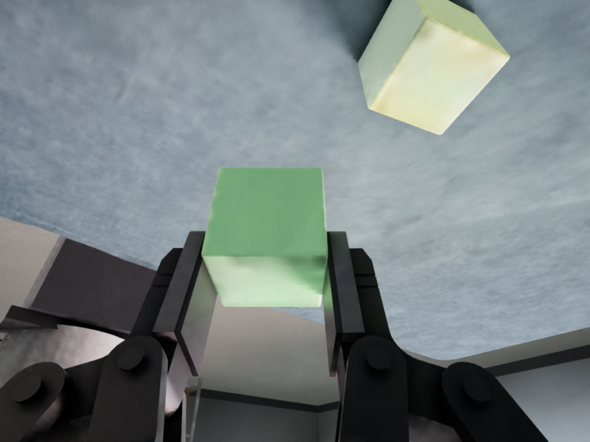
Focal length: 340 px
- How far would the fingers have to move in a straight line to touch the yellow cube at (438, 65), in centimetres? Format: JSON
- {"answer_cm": 8.7}
